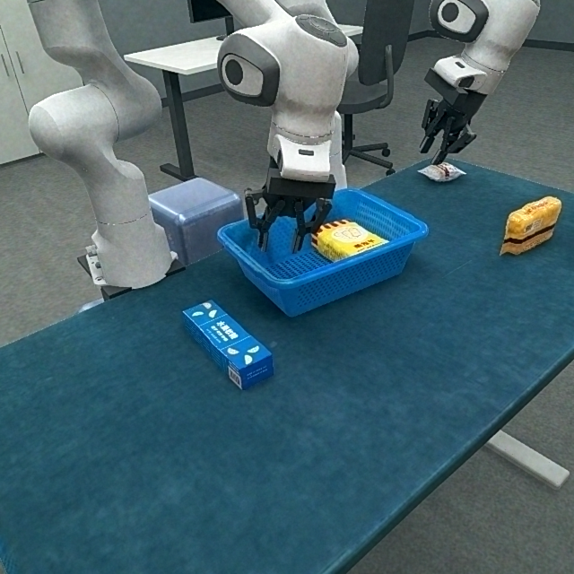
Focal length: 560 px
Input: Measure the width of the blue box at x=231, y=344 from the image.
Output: 7.3 centimetres
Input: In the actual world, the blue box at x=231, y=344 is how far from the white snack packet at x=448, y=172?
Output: 86.6 centimetres
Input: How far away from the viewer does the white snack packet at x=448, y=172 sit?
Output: 148.0 centimetres
